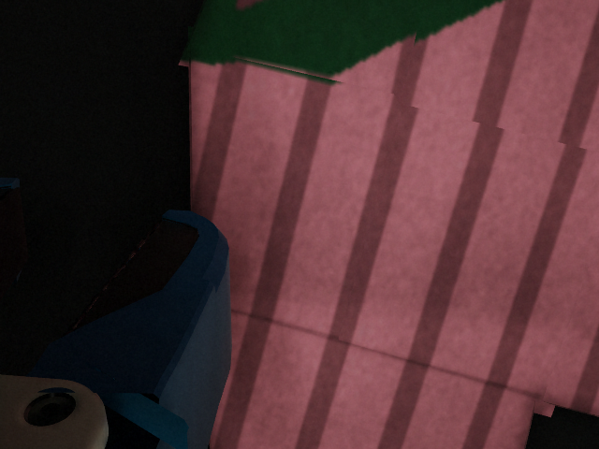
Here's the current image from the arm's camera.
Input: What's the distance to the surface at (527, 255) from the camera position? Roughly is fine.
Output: approximately 22 centimeters
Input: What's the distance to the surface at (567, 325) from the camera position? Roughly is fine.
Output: approximately 22 centimeters
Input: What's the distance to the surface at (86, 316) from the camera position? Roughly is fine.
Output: approximately 13 centimeters
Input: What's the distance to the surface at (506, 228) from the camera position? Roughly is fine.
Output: approximately 21 centimeters
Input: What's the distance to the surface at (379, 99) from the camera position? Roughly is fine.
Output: approximately 21 centimeters
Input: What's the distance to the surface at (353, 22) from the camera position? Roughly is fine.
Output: approximately 21 centimeters
